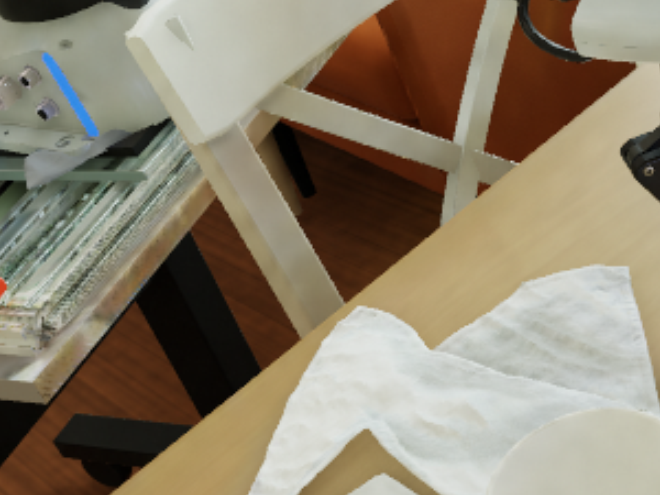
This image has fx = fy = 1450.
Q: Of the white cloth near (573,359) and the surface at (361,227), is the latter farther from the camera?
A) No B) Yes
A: B) Yes
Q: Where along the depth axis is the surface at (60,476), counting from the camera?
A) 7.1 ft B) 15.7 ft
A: A) 7.1 ft
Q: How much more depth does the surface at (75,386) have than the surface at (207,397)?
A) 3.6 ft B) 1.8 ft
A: B) 1.8 ft
